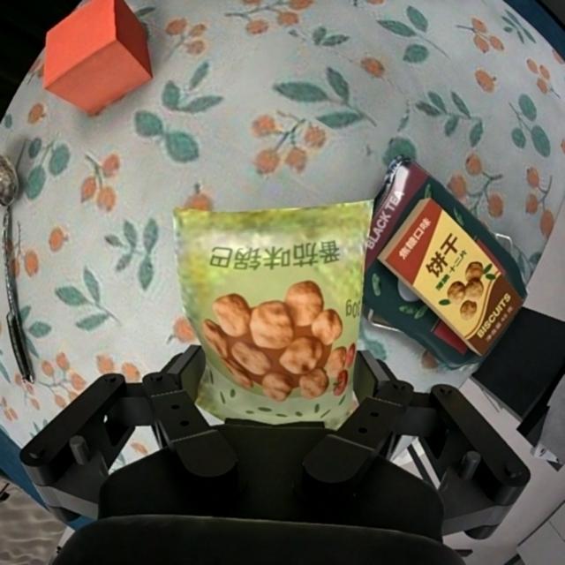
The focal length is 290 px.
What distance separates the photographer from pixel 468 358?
0.20 metres

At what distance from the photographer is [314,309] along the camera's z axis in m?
0.12

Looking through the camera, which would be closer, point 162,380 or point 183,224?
point 162,380

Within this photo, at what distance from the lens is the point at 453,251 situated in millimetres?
169

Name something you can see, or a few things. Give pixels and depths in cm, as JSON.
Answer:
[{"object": "green yellow snack bag", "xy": [256, 344], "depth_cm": 11.4}, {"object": "orange red cube", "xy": [110, 63], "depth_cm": 14.6}, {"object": "silver ladle", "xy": [7, 190], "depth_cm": 20.5}]

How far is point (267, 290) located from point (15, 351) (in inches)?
12.68

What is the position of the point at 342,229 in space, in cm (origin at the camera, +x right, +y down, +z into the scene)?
(2.8, -2.5, 12.9)

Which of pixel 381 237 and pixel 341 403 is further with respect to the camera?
pixel 381 237

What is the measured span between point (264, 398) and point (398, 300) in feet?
0.40

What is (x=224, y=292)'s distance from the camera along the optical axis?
11.6 cm

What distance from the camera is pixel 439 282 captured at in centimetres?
17.3

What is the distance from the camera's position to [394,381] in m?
0.10

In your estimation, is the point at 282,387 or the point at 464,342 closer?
the point at 282,387

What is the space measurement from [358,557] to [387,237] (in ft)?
0.61

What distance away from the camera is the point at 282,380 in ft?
0.39

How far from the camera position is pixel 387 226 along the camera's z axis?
7.23 inches

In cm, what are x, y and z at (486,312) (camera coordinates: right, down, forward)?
(15.0, 2.2, 17.6)

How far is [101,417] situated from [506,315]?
0.25 m
